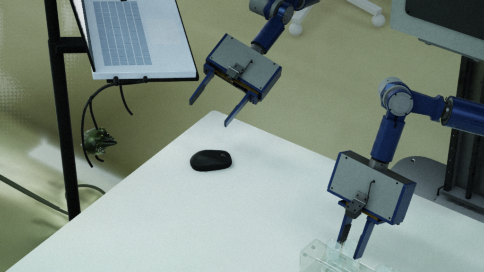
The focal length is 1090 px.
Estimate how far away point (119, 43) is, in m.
2.552
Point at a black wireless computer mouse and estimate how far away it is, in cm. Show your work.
Location: (213, 163)
Endpoints: (190, 162), (231, 158)
Apparent size = √((231 − 190)² + (162 − 158)²) = 41 px
Actual size ≈ 9.6 cm
Depth = focal length × actual size / apparent size = 1090 × 9.6 / 41 = 255.2 cm
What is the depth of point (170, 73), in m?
2.482
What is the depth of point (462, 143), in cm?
283.1
